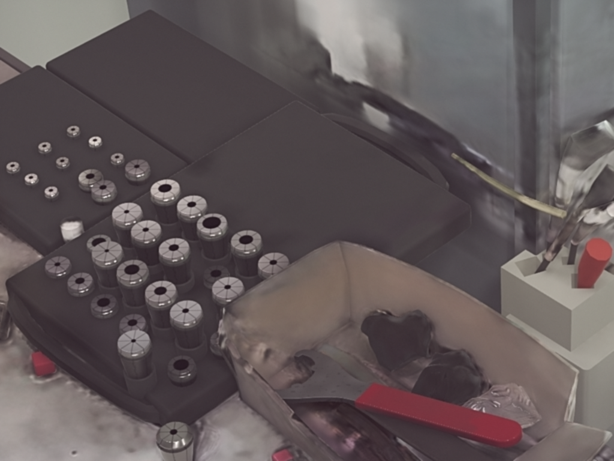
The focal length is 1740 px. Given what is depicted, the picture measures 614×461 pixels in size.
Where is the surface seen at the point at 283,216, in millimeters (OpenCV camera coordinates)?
(-22, -14, 1689)

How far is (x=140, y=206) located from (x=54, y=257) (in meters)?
0.104

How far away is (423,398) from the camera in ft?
4.818

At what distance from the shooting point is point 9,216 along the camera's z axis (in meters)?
1.745

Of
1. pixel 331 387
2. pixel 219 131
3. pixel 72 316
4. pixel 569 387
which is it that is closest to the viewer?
pixel 569 387

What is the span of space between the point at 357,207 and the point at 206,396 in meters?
0.269

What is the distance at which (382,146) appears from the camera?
1.778 m

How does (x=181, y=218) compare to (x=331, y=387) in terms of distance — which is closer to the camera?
(x=331, y=387)

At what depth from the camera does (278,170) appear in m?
1.744

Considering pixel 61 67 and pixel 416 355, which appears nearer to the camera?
pixel 416 355

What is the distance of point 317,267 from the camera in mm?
1536

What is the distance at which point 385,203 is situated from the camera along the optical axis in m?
1.693

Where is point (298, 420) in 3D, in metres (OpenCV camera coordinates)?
(-0.007, 0.156, 1.430)

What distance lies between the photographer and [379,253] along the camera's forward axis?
151.9 cm

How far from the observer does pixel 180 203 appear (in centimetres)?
165.3

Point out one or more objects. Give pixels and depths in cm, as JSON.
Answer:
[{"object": "red handled spanner wrench", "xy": [487, 430], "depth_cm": 141.4}, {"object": "collet", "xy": [243, 257], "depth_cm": 159.8}, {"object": "black rag", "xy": [406, 334], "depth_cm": 152.4}]

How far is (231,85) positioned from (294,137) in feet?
0.465

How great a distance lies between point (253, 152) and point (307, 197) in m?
0.095
